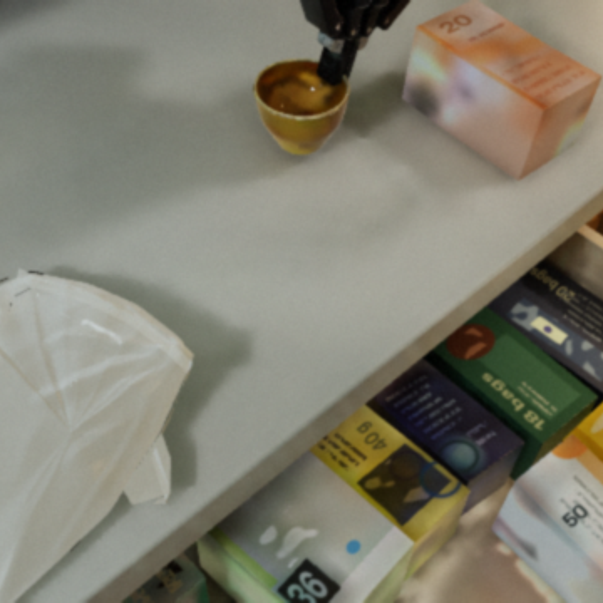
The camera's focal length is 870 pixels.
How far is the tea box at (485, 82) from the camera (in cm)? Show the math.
Physical span ≈ 15.1 cm
Endpoints: (413, 38), (577, 138)
Span in the image = √((577 − 413)² + (138 − 38)²) = 192 px
Distance from the camera = focal length × physical span / span in the image = 870 × 15.1 / 192 = 68.4 cm
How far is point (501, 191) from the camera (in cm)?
65.9
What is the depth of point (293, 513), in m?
0.608
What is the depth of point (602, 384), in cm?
71.6
